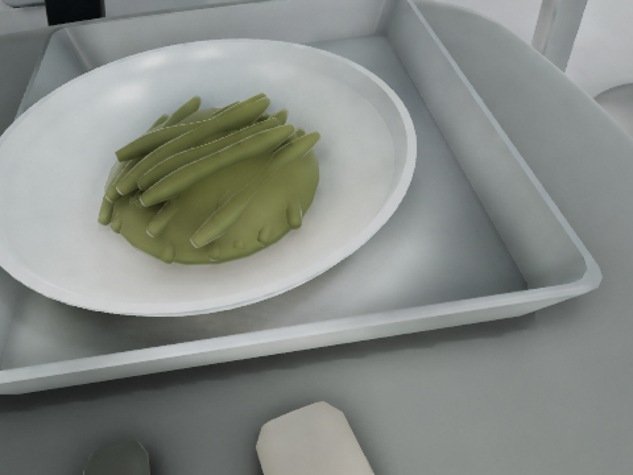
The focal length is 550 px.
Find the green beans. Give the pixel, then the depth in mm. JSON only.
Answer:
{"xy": [212, 210], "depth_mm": 179}

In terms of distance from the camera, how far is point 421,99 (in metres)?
0.248

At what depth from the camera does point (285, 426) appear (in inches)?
5.53

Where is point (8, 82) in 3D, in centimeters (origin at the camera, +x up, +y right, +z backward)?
(8.2, -16.2, -28.4)

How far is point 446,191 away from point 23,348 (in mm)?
152

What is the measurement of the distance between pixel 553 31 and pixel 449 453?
2.327 ft

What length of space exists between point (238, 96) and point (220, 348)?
0.448 feet

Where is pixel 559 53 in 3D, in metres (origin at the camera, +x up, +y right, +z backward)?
(0.244, 0.322, -0.740)

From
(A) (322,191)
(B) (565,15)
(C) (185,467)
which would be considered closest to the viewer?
(C) (185,467)

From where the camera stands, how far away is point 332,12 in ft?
0.943

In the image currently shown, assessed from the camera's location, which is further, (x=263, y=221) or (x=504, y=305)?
(x=263, y=221)

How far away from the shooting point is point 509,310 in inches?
6.09

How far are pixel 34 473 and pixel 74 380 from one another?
25 millimetres

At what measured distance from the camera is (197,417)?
150 mm

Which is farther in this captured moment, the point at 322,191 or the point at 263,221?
the point at 322,191

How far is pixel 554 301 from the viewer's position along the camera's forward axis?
15.2 centimetres

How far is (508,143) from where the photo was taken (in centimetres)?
19.1

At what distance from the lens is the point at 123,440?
0.147 metres
